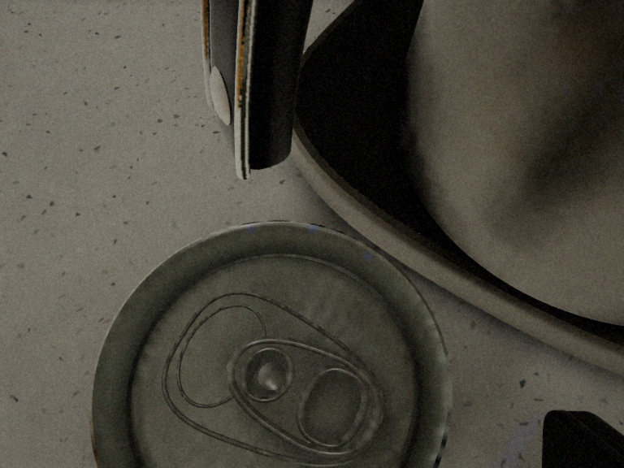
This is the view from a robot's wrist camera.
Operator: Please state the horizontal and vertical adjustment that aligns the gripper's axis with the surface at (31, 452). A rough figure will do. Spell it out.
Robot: Seven centimetres left, three centimetres down.
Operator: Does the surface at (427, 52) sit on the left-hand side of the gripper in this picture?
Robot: No.
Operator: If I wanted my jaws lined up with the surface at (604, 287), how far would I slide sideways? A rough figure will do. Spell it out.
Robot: Eight centimetres right.
